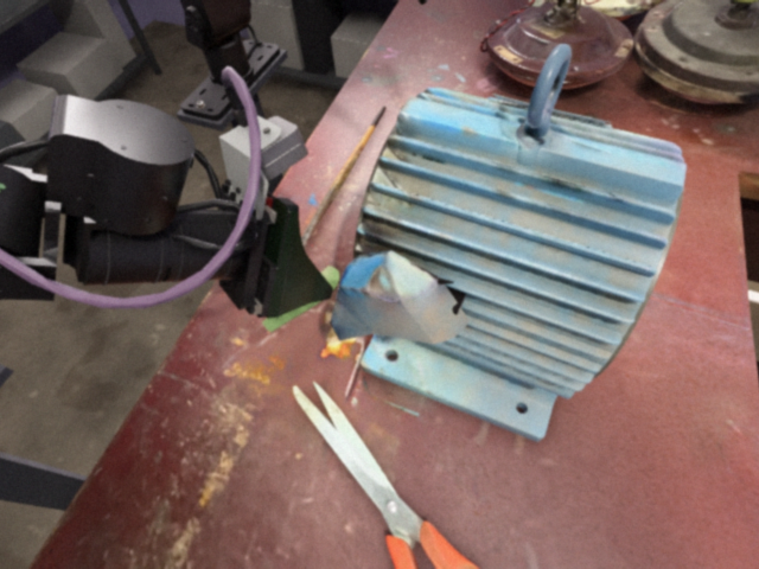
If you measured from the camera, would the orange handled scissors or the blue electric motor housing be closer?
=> the blue electric motor housing
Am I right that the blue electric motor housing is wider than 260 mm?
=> no
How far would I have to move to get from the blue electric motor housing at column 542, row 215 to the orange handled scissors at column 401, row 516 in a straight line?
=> 266 mm
